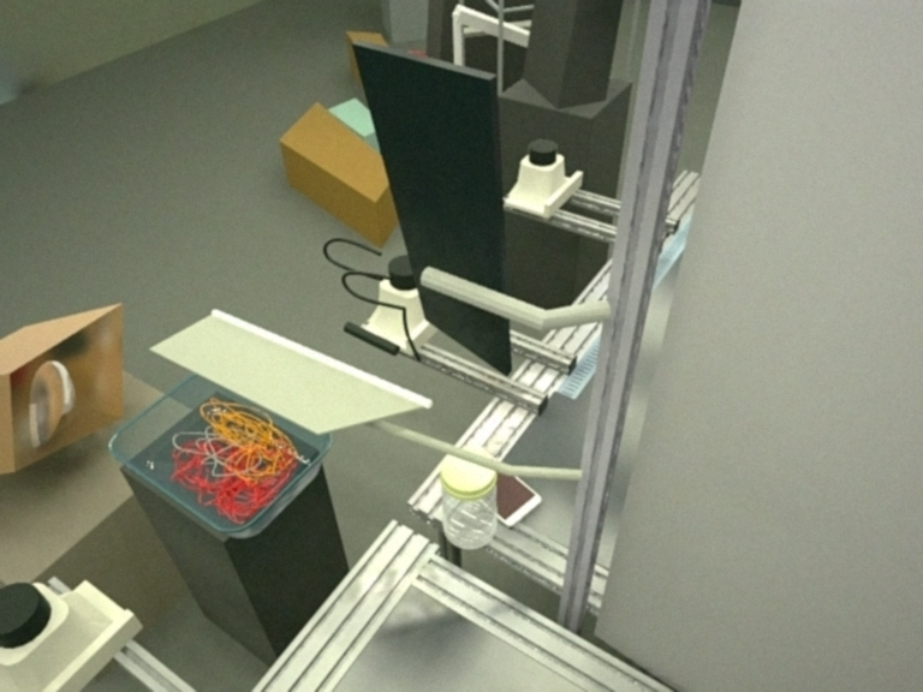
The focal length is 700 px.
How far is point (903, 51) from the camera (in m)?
0.416
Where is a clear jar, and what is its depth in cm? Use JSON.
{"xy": [464, 501], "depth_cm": 97.9}
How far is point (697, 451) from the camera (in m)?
0.699
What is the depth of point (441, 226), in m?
0.617
